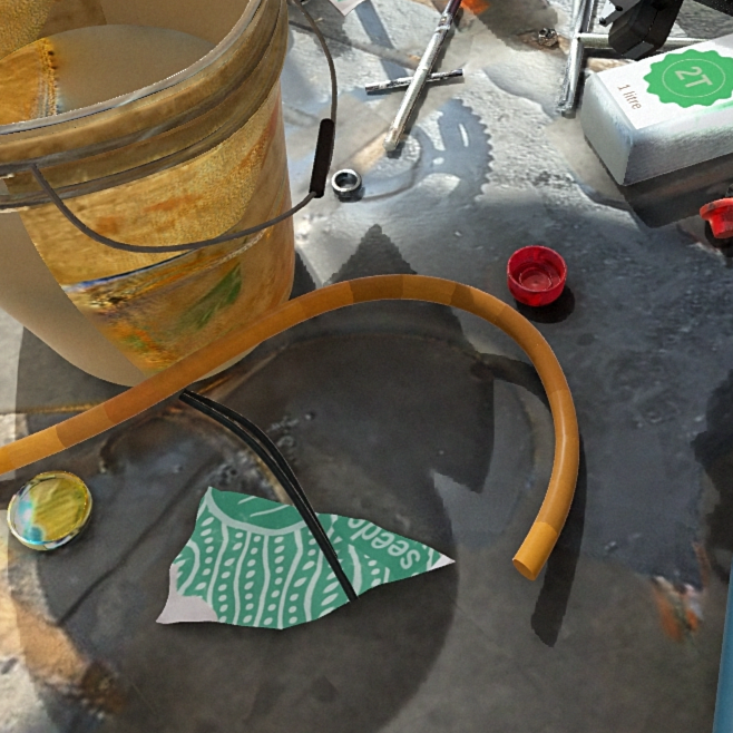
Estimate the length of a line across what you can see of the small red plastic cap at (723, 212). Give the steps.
Physical size ≈ 3.0 cm
Opposite edges: (720, 199), (729, 237)
Size in pixels = sqrt((729 - 720)^2 + (237 - 199)^2) = 39 px
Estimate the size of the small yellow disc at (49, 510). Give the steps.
Physical size ≈ 5.2 cm
Opposite edges: (20, 540), (80, 480)
Size in pixels = sqrt((80 - 20)^2 + (540 - 480)^2) = 85 px
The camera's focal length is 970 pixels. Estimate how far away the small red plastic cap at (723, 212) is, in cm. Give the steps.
Depth = focal length * physical size / size in pixels = 970 * 3.0 / 39 = 74.6 cm
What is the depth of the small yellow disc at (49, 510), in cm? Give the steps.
Depth = focal length * physical size / size in pixels = 970 * 5.2 / 85 = 59.3 cm
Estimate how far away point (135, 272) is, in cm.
53.7
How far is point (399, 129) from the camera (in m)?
0.786
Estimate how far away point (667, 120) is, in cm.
71.5
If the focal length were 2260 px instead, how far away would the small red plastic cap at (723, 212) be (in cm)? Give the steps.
Depth = focal length * physical size / size in pixels = 2260 * 3.0 / 39 = 173.8 cm
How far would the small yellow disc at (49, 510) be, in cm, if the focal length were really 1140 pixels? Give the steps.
Depth = focal length * physical size / size in pixels = 1140 * 5.2 / 85 = 69.7 cm
